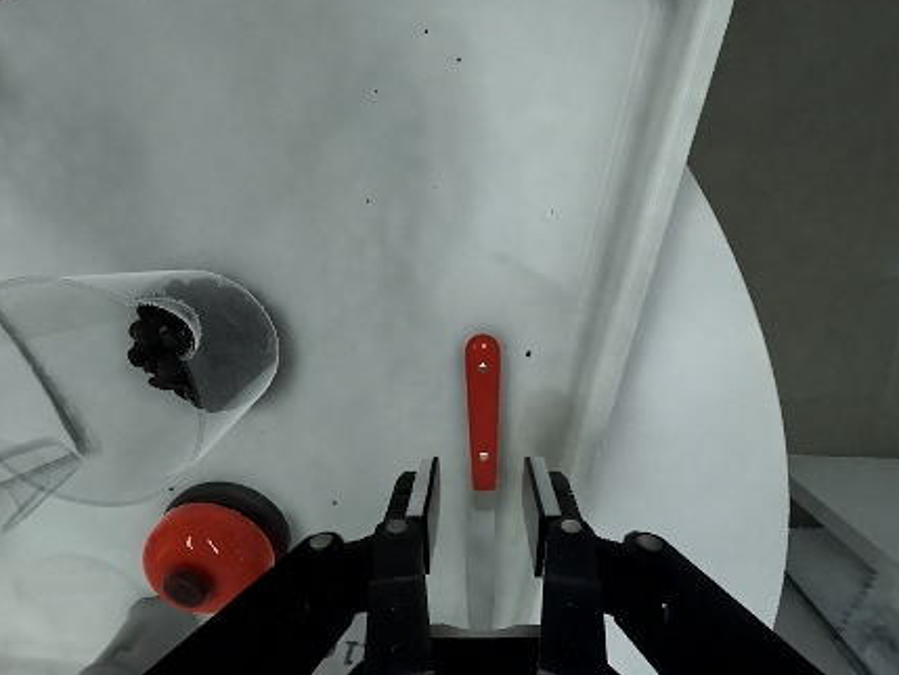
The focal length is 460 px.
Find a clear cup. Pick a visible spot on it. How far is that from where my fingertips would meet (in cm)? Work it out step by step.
Where the fingertips would meet: at (481, 482), depth ≈ 16.6 cm
Clear cup: at (17, 376), depth ≈ 16.6 cm
Ahead = object depth - fingertip depth = 16.6 - 16.6 = 0.0 cm
Right of the fingertips ≈ -16.9 cm
Down from the fingertips ≈ -3.8 cm
Distance = √(ahead² + right² + down²) = √(0.0² + (-16.9)² + (-3.8)²) = 17.3 cm
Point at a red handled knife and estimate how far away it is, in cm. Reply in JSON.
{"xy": [476, 355], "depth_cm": 22.1}
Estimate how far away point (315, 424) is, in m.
0.245
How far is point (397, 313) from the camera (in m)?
0.225
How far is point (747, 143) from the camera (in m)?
0.853
